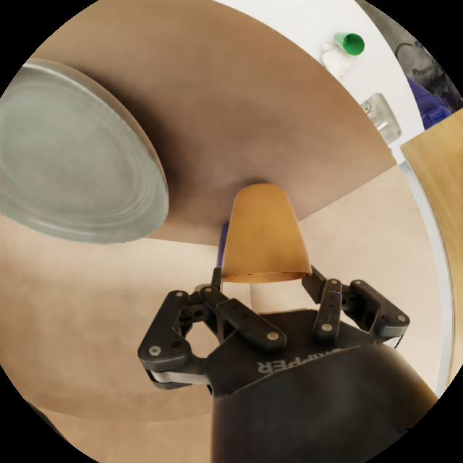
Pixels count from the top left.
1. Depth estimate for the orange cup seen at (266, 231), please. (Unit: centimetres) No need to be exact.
Around 13 centimetres.
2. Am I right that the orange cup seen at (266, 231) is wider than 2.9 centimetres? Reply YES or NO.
YES
